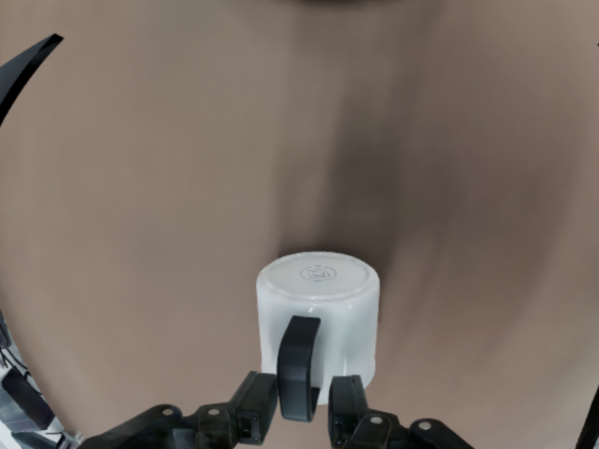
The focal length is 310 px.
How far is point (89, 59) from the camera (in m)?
0.17
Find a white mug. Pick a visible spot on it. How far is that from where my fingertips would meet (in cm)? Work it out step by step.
Where the fingertips would meet: at (304, 388), depth ≈ 16.7 cm
White mug: at (309, 291), depth ≈ 18.6 cm
Forward = object depth - fingertip depth = 18.6 - 16.7 = 1.9 cm
Right of the fingertips ≈ 0.3 cm
Down from the fingertips ≈ -5.5 cm
Distance = √(forward² + right² + down²) = √(1.9² + 0.3² + (-5.5)²) = 5.8 cm
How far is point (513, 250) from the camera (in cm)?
24.6
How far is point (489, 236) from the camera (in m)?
0.24
